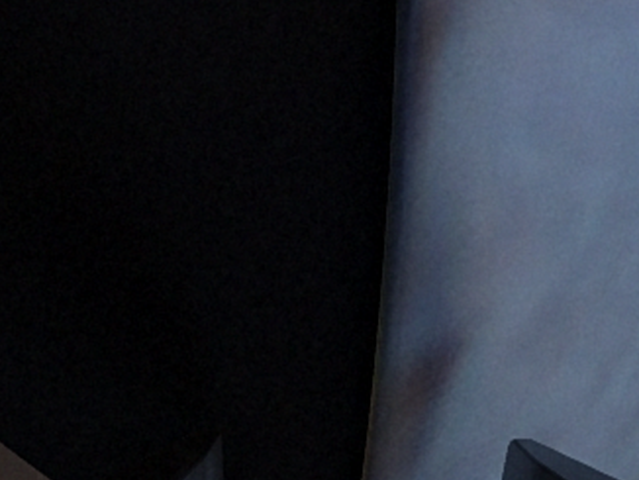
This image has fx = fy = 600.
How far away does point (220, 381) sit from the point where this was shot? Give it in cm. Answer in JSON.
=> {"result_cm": 11.0}
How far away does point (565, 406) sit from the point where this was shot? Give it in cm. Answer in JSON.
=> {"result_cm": 12.8}
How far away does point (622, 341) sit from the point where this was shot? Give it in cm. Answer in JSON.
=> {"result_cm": 13.2}
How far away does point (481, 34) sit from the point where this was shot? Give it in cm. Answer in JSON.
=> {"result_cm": 10.3}
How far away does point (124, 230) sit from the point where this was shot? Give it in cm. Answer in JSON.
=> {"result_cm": 9.8}
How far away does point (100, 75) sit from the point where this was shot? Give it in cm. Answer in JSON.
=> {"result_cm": 9.2}
